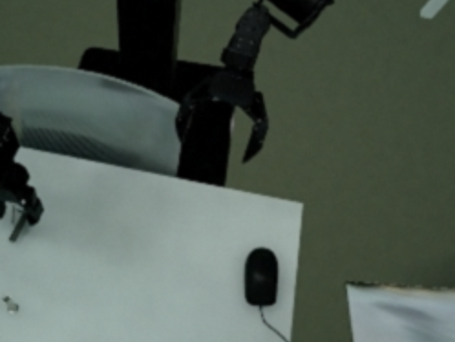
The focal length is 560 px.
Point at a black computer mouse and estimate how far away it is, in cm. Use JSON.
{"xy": [258, 258], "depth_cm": 107.1}
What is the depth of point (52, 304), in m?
1.051
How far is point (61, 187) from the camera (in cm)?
118.1
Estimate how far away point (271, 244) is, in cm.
112.8
